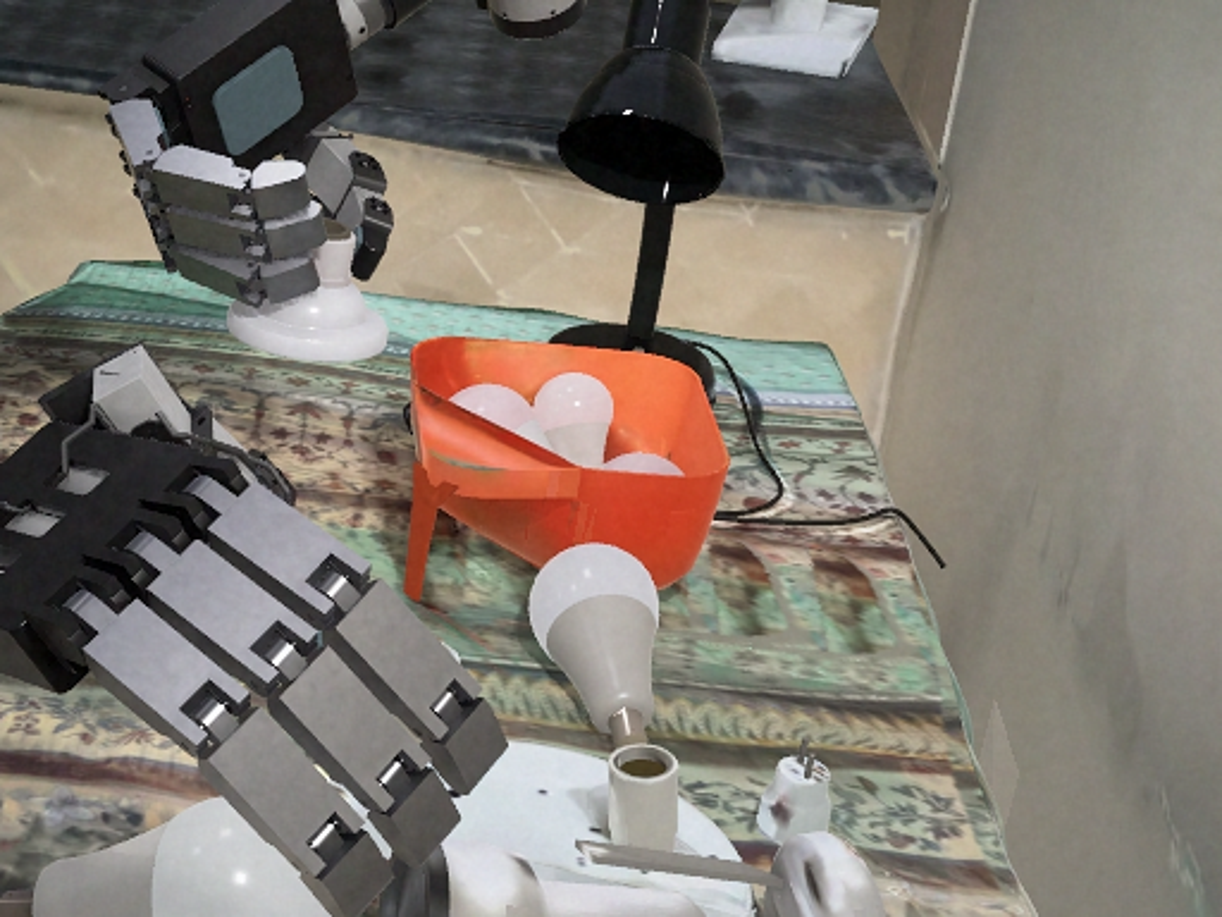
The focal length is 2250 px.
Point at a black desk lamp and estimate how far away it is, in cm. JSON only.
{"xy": [645, 94], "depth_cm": 168.9}
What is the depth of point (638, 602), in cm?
146.0
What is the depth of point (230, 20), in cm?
132.7
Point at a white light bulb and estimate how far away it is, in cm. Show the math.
Pixel: (616, 631)
Edges: (542, 647), (653, 647)
Size in pixels = 653 - 542 = 111 px
True size ≈ 7.4 cm
Depth = focal length × true size / size in pixels = 2250 × 7.4 / 111 = 150.0 cm
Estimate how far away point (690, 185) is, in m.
1.782
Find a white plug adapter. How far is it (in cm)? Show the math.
Pixel: (786, 817)
Edges: (763, 790), (828, 790)
Size in pixels = 828 - 763 = 65 px
True size ≈ 4.0 cm
Depth = focal length × true size / size in pixels = 2250 × 4.0 / 65 = 138.5 cm
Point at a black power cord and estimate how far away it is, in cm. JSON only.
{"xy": [848, 521], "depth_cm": 176.5}
